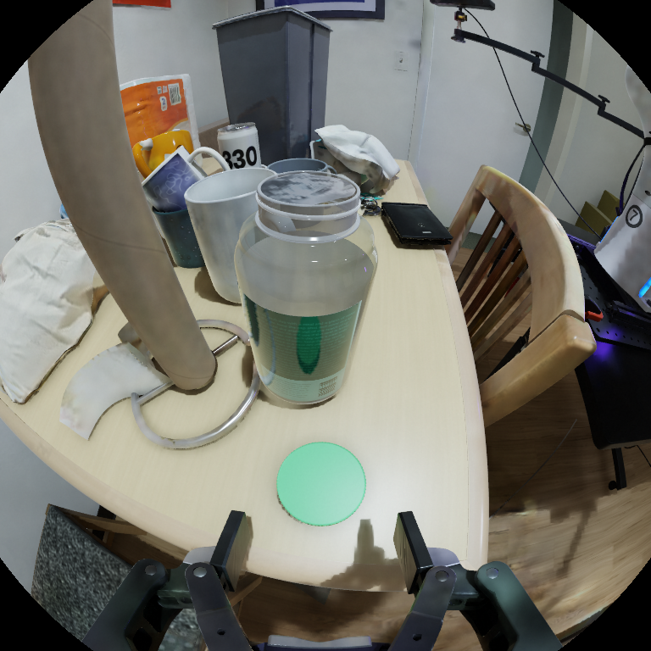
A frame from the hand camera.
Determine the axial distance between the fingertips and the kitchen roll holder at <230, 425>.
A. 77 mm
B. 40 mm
A. 77 mm
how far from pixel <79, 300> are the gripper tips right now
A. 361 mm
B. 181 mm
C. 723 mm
A. 361 mm
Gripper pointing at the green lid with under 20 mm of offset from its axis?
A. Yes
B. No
A. Yes
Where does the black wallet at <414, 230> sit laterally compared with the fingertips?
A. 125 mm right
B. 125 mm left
A. 125 mm right
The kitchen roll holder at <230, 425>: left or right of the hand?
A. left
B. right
A. left
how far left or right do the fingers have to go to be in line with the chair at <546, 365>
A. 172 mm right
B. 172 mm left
A. 172 mm right
